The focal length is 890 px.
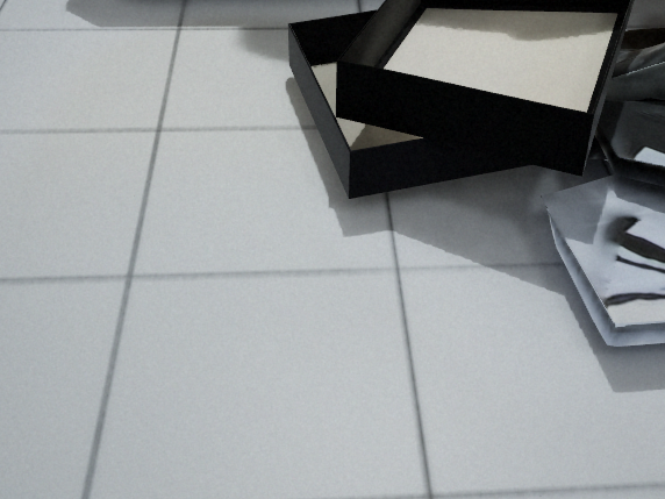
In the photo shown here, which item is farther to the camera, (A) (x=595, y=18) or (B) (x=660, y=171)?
(A) (x=595, y=18)

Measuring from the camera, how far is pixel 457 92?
101.0cm

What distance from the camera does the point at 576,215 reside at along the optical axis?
1015mm

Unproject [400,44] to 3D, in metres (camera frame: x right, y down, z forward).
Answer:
(0.096, -0.289, 1.249)

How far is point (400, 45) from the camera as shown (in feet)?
4.090

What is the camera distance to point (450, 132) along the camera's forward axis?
1.041 m

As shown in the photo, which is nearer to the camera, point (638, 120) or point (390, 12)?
point (638, 120)

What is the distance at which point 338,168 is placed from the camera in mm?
1121

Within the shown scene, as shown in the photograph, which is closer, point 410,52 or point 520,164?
point 520,164

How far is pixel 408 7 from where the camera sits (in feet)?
4.238

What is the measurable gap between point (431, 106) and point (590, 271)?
0.875 feet

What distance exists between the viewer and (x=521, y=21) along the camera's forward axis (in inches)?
50.17

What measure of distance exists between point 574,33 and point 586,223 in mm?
362

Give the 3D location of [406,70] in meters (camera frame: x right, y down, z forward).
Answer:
(0.099, -0.241, 1.190)

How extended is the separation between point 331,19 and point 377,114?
309 millimetres

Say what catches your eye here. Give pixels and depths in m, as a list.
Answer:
- black tray [500,35]: 1.247 m

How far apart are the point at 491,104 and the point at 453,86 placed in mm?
48

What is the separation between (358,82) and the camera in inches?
42.16
